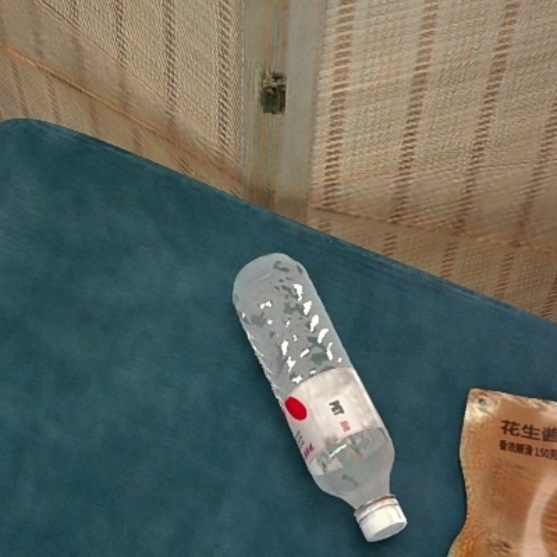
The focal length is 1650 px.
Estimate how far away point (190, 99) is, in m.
1.36
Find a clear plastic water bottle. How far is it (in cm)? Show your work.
Position in the image: (291, 341)
Edges: (258, 257), (372, 503)
Size in pixels = sqrt((372 - 258)^2 + (503 - 257)^2) = 271 px
Physical size ≈ 20.1 cm
Distance = focal length * physical size / size in pixels = 1650 * 20.1 / 271 = 122.4 cm
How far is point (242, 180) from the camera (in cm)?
136.9
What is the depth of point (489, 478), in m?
1.19
